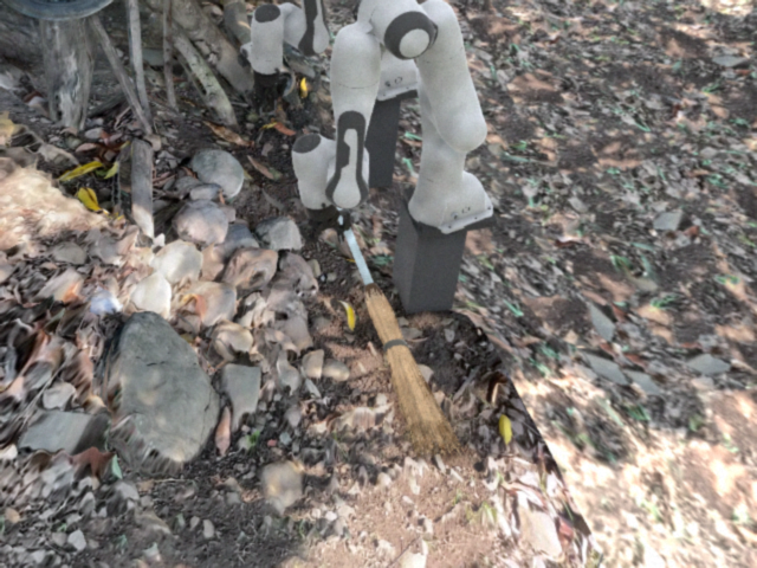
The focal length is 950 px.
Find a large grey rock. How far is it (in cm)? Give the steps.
Location: (162, 431)
Edge pixels: (110, 355), (202, 448)
Size in the image = sqrt((202 - 110)^2 + (448 - 355)^2) = 131 px
True size: about 30.2 cm
Distance = focal length * true size / size in the image = 950 * 30.2 / 131 = 219.0 cm
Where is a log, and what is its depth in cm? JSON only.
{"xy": [228, 121], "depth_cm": 302.9}
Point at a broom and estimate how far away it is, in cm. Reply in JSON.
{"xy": [419, 415], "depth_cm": 235.6}
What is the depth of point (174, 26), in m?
2.93
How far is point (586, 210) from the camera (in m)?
3.34
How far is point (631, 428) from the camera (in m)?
2.65
